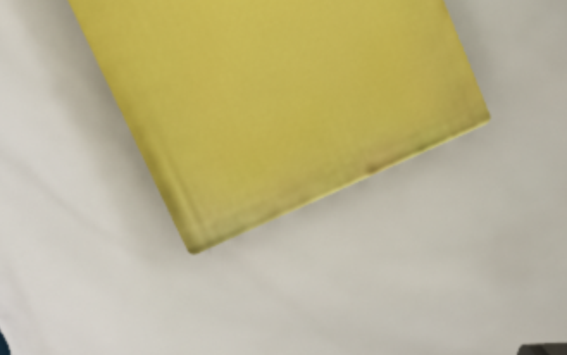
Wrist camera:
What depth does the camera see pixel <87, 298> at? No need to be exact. Somewhere near 11 in.
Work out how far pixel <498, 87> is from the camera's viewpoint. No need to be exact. Around 11 in.
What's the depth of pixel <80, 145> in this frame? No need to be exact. About 10 in from the camera.
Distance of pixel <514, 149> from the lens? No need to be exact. Pixel <514, 149> sits about 11 in away.
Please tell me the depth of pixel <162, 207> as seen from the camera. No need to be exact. About 11 in from the camera.
